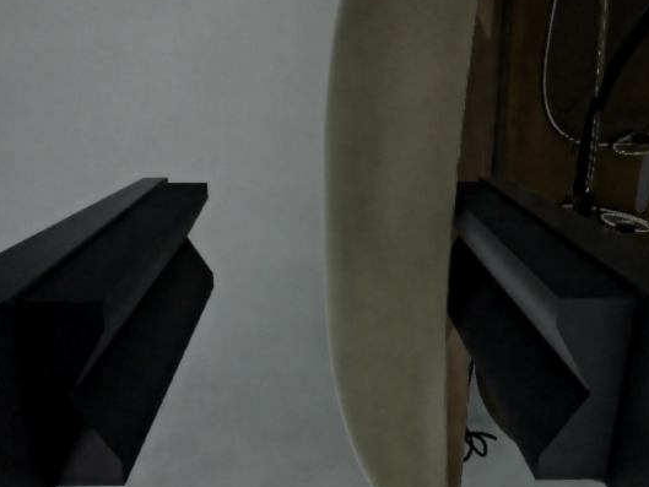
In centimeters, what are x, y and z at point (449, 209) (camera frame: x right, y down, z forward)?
(2.0, -0.5, 9.0)

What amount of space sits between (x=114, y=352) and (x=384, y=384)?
5.5 cm

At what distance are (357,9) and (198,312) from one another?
0.058m

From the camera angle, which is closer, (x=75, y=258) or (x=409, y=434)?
(x=75, y=258)

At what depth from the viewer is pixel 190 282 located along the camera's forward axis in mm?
99

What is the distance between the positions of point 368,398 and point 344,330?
1.4 cm

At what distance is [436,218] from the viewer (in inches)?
3.60

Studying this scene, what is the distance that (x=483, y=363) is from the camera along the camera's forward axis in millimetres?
79

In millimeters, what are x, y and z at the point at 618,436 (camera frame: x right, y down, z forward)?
(30, 20, 58)

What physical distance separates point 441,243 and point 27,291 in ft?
0.199

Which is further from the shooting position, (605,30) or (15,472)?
(605,30)

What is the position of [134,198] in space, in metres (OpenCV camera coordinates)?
(-0.030, -0.007, 0.090)

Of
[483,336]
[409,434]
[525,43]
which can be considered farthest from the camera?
[525,43]

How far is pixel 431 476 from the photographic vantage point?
11.0 centimetres

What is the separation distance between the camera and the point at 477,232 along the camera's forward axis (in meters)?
0.082

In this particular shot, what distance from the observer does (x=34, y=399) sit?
2.22 inches

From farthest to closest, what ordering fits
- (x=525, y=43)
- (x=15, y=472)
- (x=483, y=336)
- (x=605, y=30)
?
1. (x=525, y=43)
2. (x=605, y=30)
3. (x=483, y=336)
4. (x=15, y=472)

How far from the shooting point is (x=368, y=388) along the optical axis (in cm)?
11.0

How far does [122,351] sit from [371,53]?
0.060 meters

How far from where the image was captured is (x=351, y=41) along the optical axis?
3.81 inches

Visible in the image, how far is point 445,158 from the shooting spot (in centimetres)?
8.8

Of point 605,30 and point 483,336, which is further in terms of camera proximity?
point 605,30

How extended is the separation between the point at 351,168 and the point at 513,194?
0.091 ft
